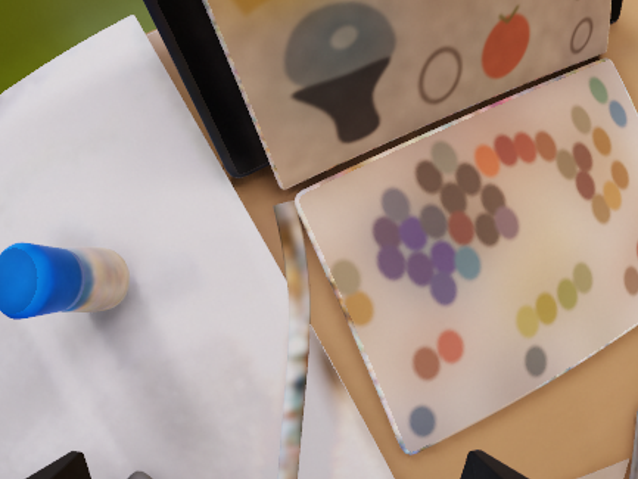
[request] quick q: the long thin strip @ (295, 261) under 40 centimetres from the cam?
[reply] Yep
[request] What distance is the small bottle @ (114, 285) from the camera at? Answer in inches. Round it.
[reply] 7 inches
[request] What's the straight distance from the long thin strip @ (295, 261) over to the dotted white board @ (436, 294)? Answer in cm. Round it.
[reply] 6 centimetres
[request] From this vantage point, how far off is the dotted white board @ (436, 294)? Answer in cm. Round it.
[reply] 21 centimetres
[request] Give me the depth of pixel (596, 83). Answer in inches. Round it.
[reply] 9 inches
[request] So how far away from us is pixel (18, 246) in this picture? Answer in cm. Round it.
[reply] 12 centimetres
